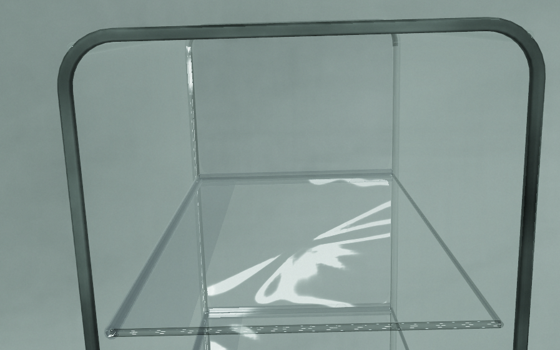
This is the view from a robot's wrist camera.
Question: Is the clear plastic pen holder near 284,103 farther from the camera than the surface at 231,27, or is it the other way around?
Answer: the clear plastic pen holder near 284,103

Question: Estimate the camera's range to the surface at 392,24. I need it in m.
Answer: 0.082 metres

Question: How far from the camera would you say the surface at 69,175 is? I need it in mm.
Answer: 87 millimetres

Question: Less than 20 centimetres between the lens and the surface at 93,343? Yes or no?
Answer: yes

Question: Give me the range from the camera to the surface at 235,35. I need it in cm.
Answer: 8.3 centimetres

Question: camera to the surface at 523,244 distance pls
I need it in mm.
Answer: 89 millimetres

